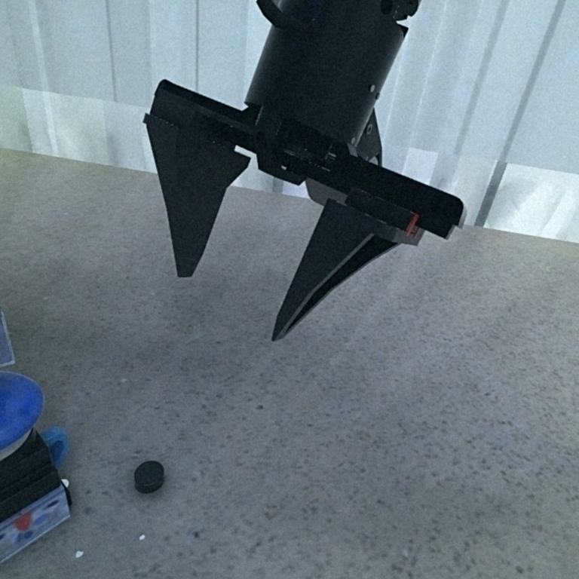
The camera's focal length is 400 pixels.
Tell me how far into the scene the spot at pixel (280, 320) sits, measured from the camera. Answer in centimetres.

19.2 centimeters.

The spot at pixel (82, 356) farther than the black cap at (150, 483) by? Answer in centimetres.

8.3 centimeters.

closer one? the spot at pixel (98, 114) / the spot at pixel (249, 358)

The spot at pixel (249, 358).

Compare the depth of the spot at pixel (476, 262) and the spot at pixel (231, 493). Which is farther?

The spot at pixel (476, 262).

